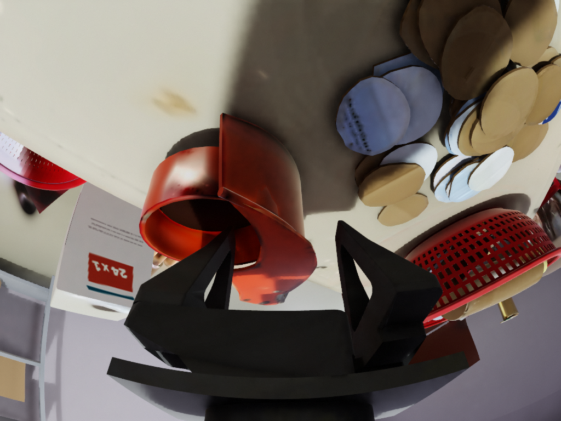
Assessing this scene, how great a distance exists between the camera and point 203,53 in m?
0.097

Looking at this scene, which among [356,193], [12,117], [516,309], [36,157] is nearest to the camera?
[12,117]

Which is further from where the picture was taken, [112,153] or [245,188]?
[112,153]

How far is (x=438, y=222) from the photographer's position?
0.871ft

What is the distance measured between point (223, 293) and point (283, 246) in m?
0.040

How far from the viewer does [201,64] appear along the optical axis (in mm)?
102

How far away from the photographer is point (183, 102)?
0.116m

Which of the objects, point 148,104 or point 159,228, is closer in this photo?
point 148,104

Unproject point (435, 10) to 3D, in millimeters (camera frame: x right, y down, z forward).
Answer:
(67, -86, 75)

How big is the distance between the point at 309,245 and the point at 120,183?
0.130 metres

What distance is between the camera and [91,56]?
0.083 metres

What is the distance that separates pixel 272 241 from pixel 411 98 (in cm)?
10.7

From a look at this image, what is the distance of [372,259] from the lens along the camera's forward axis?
0.313 feet

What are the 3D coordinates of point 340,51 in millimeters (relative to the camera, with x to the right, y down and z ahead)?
(28, -73, 104)

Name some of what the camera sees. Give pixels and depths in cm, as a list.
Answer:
- red plastic basket (424, 247): 27.9 cm
- white cardboard disc (376, 131): 13.8 cm
- brown cardboard disc (475, 41): 8.3 cm
- orange tape dispenser (192, 186): 10.1 cm

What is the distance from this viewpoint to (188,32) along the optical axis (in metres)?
0.087

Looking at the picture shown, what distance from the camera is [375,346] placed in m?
0.087
